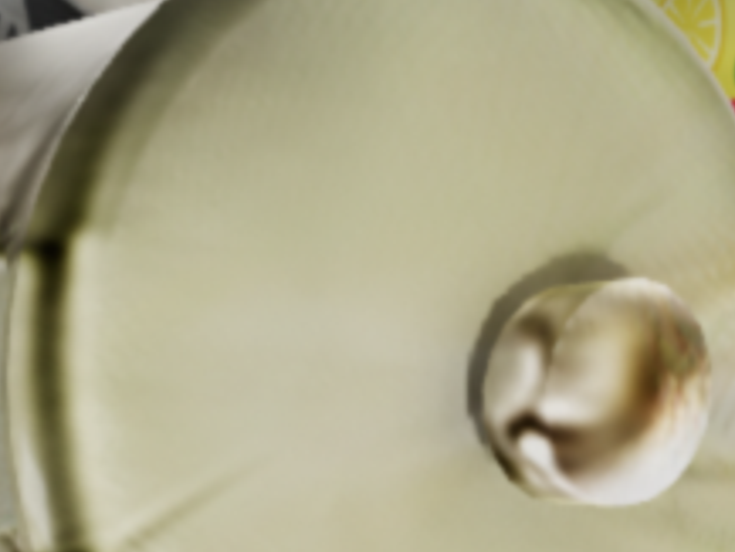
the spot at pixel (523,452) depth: 7.8 inches
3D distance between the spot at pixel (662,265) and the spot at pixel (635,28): 1.4 inches
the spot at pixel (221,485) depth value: 7.3 inches
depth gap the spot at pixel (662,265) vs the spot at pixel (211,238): 1.9 inches
